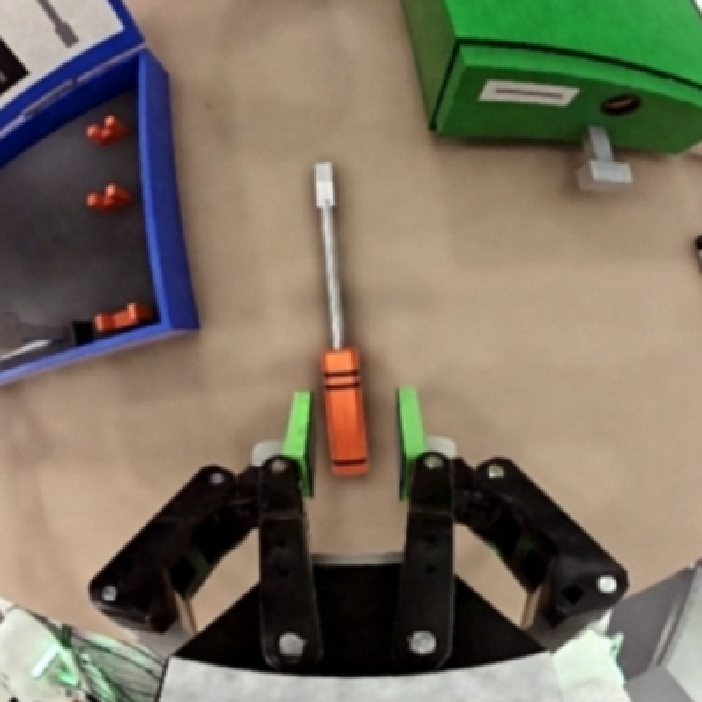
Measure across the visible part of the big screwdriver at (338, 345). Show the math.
True size: about 16.4 cm
Edge pixels: (320, 164), (351, 474)
Size in pixels = sqrt((351 - 320)^2 + (474 - 164)^2) = 312 px
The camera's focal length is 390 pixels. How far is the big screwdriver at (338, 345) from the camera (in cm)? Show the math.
Distance from the camera = focal length * true size / size in pixels = 390 * 16.4 / 312 = 20.5 cm
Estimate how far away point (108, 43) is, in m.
0.158
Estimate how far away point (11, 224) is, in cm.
20.6
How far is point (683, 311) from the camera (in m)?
0.194
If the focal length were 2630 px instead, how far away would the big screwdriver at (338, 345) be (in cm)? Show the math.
Distance from the camera = focal length * true size / size in pixels = 2630 * 16.4 / 312 = 138.2 cm
